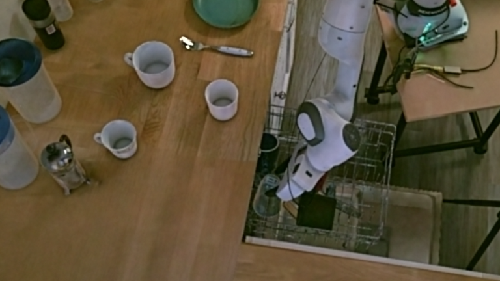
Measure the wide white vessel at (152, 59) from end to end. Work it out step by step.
Actual span ~ 12.0 cm
Edges: (140, 45), (171, 81)
Apparent span = sqrt((171 - 140)**2 + (81 - 45)**2) = 48 px
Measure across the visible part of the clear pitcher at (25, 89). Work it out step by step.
Actual span ~ 23.1 cm
Edges: (4, 39), (40, 122)
Apparent span = sqrt((40 - 4)**2 + (122 - 39)**2) = 90 px
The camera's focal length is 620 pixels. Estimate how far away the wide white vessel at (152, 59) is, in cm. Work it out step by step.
Depth = focal length * actual span / apparent span = 620 * 12.0 / 48 = 155.0 cm
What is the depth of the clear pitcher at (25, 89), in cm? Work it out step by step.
Depth = focal length * actual span / apparent span = 620 * 23.1 / 90 = 159.1 cm
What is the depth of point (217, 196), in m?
1.539
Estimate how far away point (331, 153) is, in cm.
151.8
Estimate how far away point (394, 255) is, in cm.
216.8
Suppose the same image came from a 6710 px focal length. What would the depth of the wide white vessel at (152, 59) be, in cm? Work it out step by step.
Depth = focal length * actual span / apparent span = 6710 * 12.0 / 48 = 1677.5 cm
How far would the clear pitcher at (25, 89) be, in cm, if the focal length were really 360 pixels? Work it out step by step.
Depth = focal length * actual span / apparent span = 360 * 23.1 / 90 = 92.4 cm
